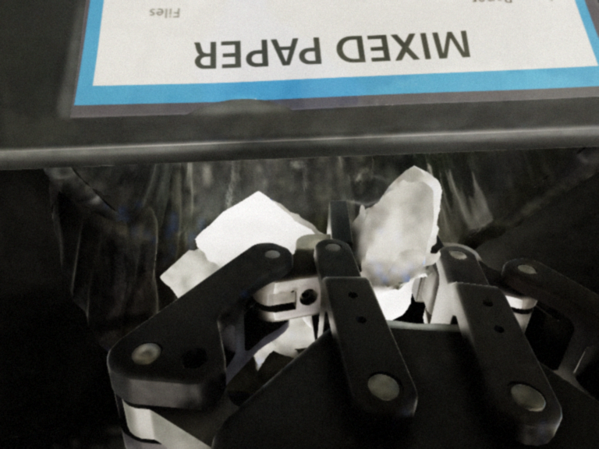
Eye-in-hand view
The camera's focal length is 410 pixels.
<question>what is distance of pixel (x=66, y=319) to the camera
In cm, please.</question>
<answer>roughly 33.3 centimeters</answer>
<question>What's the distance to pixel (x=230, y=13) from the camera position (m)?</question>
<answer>roughly 0.229 meters</answer>
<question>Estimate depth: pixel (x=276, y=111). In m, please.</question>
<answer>roughly 0.208 meters</answer>
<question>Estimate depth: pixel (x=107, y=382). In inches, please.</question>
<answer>roughly 15.6 inches</answer>
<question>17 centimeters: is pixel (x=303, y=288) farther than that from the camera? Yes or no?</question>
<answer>no</answer>
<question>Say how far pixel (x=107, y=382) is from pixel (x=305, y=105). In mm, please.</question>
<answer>roughly 341 millimeters</answer>
